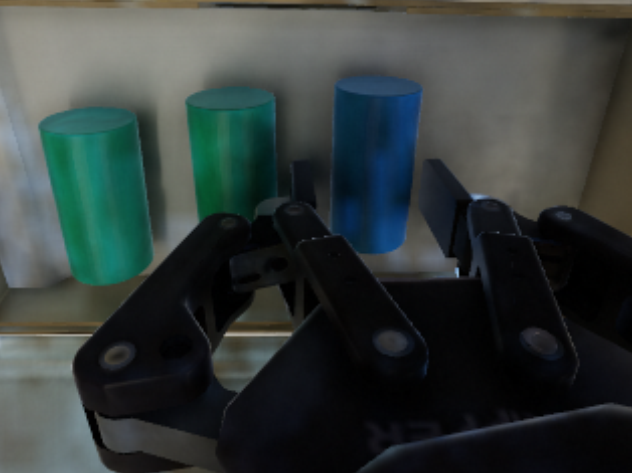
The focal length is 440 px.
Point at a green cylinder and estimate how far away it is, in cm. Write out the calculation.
Position in the image: (97, 216)
Edge pixels: (84, 106), (114, 283)
Span in the image = √((114 − 84)² + (283 − 106)²) = 180 px
Physical span ≈ 6.6 cm
Distance = focal length × physical span / span in the image = 440 × 6.6 / 180 = 16.1 cm
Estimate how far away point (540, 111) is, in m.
0.172
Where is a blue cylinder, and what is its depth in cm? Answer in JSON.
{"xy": [365, 113], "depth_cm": 14.1}
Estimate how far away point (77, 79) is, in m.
0.161
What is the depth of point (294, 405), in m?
0.072
